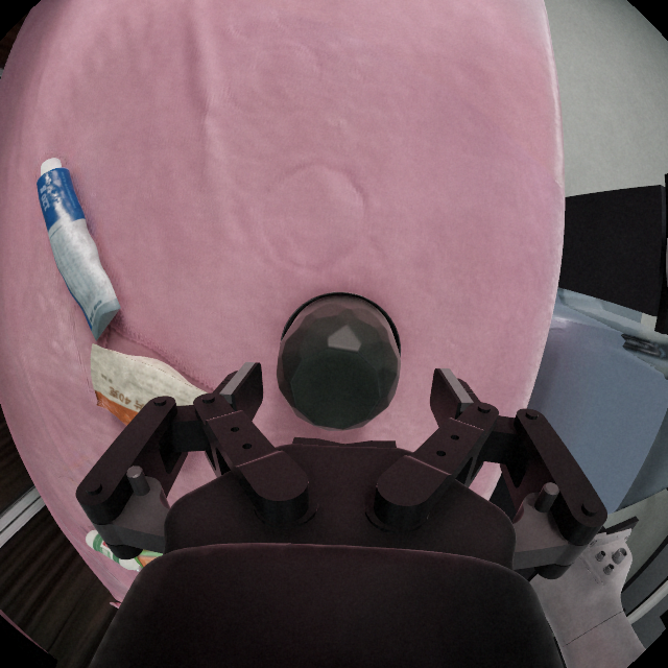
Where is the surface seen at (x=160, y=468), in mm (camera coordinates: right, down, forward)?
(-57, 44, 83)

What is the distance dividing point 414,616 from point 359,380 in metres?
0.13

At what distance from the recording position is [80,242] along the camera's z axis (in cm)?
19.0

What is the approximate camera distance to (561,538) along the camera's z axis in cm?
4.9

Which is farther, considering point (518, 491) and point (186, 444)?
point (186, 444)

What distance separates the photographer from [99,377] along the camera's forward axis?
0.648 ft

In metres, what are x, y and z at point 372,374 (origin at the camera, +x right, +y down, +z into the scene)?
(0.019, 0.020, 0.147)

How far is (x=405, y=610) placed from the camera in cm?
1.9

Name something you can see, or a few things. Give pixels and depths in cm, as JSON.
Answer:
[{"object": "black container", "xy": [316, 361], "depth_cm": 14.8}]

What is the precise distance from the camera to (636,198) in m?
0.20

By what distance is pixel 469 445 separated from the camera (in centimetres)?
7.3

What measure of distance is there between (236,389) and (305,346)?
1.77 inches

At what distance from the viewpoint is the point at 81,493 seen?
5.1 centimetres

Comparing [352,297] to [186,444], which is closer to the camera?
[186,444]

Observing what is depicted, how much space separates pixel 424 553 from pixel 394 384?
0.437 ft

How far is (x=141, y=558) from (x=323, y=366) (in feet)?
1.48

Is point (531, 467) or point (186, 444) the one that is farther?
point (186, 444)

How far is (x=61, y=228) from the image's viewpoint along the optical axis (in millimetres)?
178
